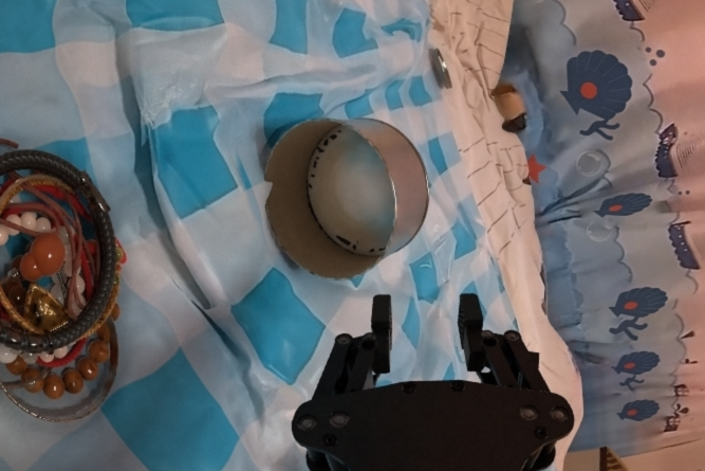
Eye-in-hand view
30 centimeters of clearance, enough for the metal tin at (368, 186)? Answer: Yes
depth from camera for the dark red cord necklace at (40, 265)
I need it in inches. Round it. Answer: The dark red cord necklace at (40, 265) lies at roughly 3 inches from the camera.
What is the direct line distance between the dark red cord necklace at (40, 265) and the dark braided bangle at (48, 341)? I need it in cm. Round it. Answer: From the dark red cord necklace at (40, 265) to the dark braided bangle at (48, 341) it is 3 centimeters.
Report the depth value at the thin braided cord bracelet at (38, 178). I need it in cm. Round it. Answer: Seen from the camera, the thin braided cord bracelet at (38, 178) lies at a depth of 10 centimeters.
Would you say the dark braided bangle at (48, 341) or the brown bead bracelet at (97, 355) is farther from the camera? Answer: Between the brown bead bracelet at (97, 355) and the dark braided bangle at (48, 341), the one that lies farther from the camera is the brown bead bracelet.
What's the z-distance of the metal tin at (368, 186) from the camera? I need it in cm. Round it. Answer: The z-distance from the camera to the metal tin at (368, 186) is 26 centimeters.
